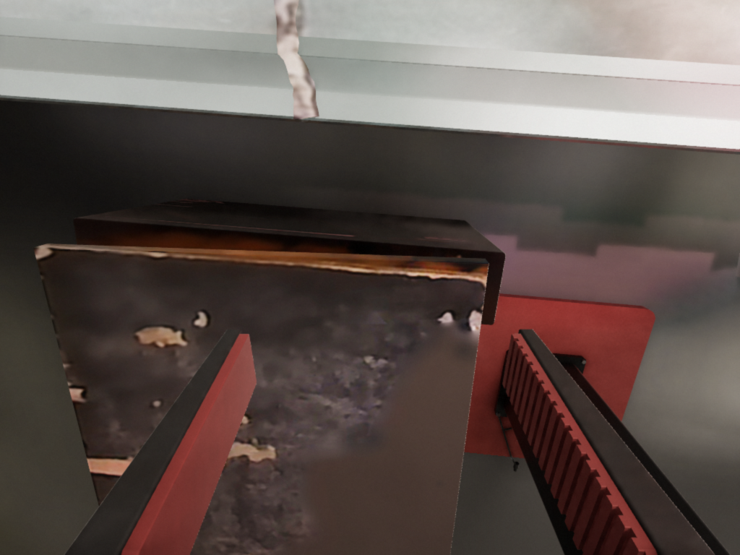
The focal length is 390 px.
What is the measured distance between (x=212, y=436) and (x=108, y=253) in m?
0.513

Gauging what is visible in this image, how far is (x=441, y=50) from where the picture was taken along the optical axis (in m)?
0.257

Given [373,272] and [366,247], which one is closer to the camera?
[373,272]

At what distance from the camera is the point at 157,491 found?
0.078 m

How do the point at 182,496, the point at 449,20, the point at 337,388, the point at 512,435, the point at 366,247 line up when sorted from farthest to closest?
the point at 512,435 > the point at 366,247 > the point at 337,388 > the point at 449,20 > the point at 182,496

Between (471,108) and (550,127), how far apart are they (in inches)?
2.06

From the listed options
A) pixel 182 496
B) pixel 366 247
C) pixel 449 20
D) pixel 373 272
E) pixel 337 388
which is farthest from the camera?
pixel 366 247

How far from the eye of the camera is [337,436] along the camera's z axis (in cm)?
58.1

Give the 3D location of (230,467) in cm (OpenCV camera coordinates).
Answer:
(-21.9, 29.7, 61.2)

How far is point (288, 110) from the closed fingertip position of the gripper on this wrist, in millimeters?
182

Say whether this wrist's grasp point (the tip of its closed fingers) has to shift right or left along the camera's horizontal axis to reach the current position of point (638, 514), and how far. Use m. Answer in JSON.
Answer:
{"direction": "right", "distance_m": 0.047}

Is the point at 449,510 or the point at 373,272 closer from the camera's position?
the point at 373,272

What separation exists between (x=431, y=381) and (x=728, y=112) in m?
0.410

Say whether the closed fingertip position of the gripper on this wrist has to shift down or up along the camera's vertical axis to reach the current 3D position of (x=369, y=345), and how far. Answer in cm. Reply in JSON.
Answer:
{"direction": "down", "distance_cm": 7.0}

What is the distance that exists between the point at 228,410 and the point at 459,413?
1.638 feet

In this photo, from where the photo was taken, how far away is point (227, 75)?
0.851ft

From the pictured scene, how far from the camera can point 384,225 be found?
757 mm

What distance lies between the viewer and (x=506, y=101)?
0.252 metres

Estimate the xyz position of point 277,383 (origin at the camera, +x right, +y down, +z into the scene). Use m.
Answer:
(-0.133, 0.151, 0.558)

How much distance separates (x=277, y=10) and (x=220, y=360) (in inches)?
9.56

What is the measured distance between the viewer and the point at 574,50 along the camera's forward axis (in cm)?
25.2

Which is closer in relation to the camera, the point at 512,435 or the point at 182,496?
the point at 182,496

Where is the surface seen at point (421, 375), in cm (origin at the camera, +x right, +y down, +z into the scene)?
(7.1, 13.5, 53.9)

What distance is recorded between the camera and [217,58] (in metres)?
0.262

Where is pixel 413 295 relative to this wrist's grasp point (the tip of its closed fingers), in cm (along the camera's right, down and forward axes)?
(5.3, 0.1, 35.5)

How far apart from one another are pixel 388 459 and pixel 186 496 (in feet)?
1.826

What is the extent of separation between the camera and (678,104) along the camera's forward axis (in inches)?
9.82
